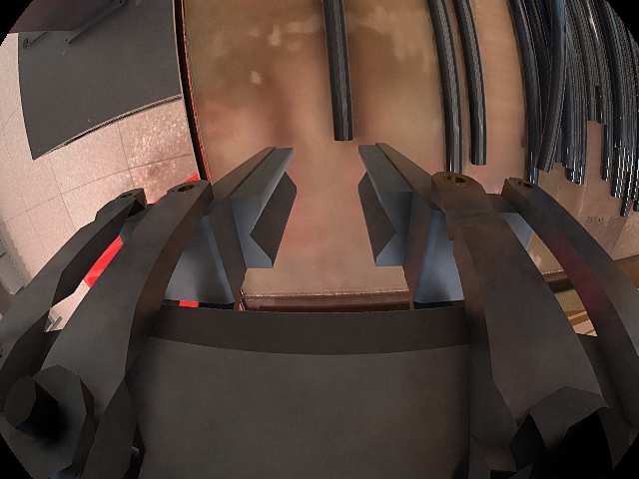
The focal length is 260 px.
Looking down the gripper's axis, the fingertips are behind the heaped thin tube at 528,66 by 2.7 centimetres.
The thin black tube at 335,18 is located 7.6 centimetres from the end effector's fingertips.
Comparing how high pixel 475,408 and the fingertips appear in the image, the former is lower.
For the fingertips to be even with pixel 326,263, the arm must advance 3.4 centimetres.
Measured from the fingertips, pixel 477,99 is 9.4 centimetres away.
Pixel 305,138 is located 3.7 centimetres from the end effector's fingertips.
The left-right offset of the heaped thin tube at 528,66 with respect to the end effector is 11.7 centimetres to the right.
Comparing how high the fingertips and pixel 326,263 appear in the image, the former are higher.
